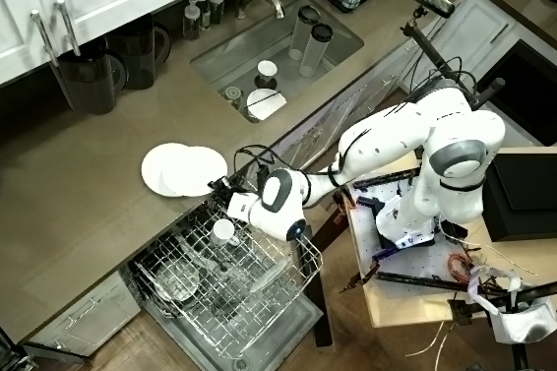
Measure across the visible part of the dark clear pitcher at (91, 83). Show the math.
Real size ≈ 22.0 cm
Edge pixels: (62, 90), (128, 76)
Size in pixels = √((128 − 62)² + (90 − 76)²) = 67 px
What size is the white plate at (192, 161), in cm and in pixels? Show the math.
Real size ≈ 20.2 cm
Edge pixels: (162, 171), (227, 171)
Size in pixels = 227 − 162 = 65 px
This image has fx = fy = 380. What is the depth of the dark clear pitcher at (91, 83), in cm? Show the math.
Depth = focal length × real size / size in pixels = 380 × 22.0 / 67 = 124.8 cm
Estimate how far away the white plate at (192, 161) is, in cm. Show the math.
Depth = focal length × real size / size in pixels = 380 × 20.2 / 65 = 118.1 cm
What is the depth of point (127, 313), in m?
1.67
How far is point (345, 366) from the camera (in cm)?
202.2
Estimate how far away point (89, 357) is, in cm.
181.5
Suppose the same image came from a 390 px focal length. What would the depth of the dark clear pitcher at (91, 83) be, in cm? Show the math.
Depth = focal length × real size / size in pixels = 390 × 22.0 / 67 = 128.1 cm
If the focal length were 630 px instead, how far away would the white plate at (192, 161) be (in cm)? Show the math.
Depth = focal length × real size / size in pixels = 630 × 20.2 / 65 = 195.8 cm
